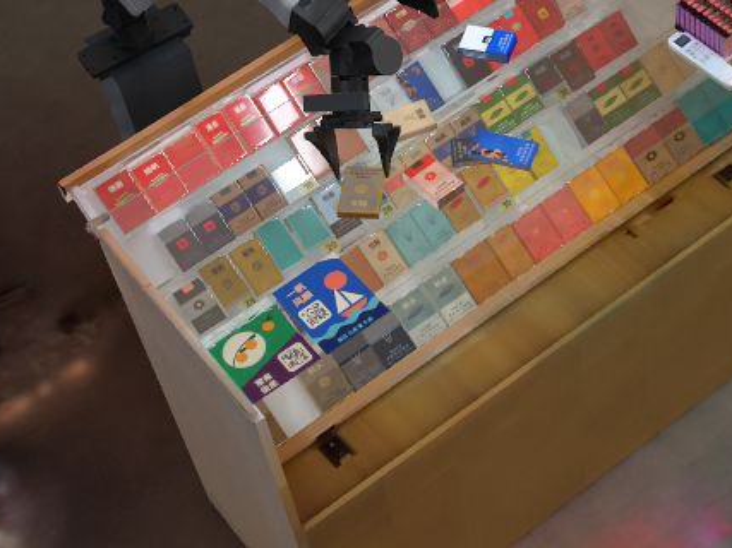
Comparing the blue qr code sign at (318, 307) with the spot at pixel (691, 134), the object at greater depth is the spot at pixel (691, 134).
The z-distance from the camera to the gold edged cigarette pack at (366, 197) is two hundred forty-four centimetres.
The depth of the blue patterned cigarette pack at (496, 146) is two hundred forty-six centimetres.
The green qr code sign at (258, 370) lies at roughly two hundred twenty-nine centimetres from the camera.
